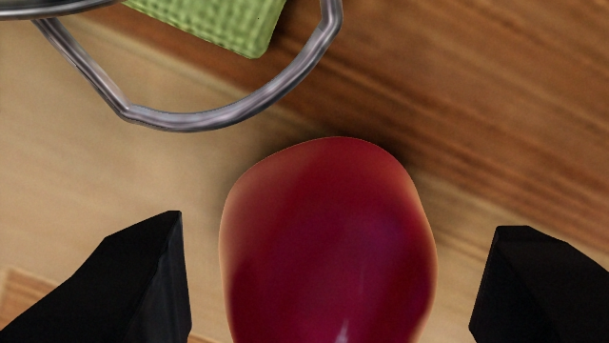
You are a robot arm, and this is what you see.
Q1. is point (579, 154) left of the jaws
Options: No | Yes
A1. No

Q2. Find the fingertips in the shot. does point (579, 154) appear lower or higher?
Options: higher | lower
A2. higher

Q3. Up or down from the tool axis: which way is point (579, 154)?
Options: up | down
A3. up

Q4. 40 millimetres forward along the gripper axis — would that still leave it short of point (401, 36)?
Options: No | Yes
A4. No

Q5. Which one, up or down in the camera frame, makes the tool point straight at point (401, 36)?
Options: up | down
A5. up

